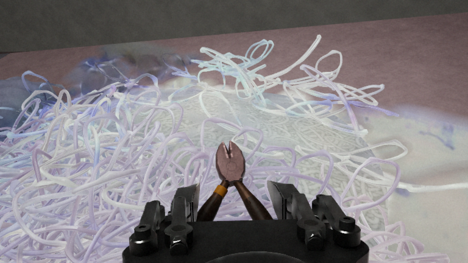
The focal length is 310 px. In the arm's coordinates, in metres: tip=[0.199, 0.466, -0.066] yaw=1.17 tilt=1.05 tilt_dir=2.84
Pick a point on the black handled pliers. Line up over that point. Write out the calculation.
Black handled pliers: at (227, 165)
Where the gripper would land: (240, 212)
Error right in the picture: about -0.003 m
Error up in the picture: about 0.015 m
Picture right, in the arm's axes = (cos(yaw), sin(yaw)) = (cos(1.17), sin(1.17)) = (0.390, 0.921)
Picture up, in the arm's axes = (-sin(yaw), cos(yaw)) = (-0.921, 0.390)
Move = error right * picture right + error up * picture up = -0.003 * (0.390, 0.921) + 0.015 * (-0.921, 0.390) = (-0.015, 0.003) m
New position = tip + move = (0.199, 0.466) + (-0.015, 0.003) = (0.184, 0.469) m
Length of the move = sqrt((-0.015)^2 + 0.003^2) = 0.015 m
Lined up before moving (within 0.02 m)? 0.015 < 0.02, so yes
